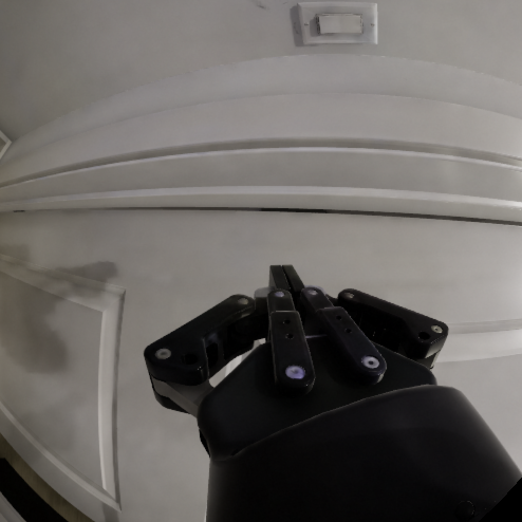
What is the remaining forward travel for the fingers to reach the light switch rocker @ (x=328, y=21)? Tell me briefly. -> About 18.6 cm.
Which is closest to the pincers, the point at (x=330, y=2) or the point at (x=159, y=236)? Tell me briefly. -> It's the point at (x=159, y=236).
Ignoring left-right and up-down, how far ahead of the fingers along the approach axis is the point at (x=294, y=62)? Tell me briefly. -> 23.8 cm in the pointing direction.
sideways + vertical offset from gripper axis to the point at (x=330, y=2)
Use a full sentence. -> It's 10.4 cm to the right and 31.6 cm up in the gripper's frame.
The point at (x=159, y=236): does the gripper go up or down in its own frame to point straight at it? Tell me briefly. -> It's down in the gripper's frame.
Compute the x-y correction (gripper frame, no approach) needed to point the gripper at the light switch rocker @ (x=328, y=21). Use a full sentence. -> 10.4 cm to the right and 29.1 cm up should do it.
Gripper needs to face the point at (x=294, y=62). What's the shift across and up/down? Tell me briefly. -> Approximately 6.3 cm to the right and 23.5 cm up.
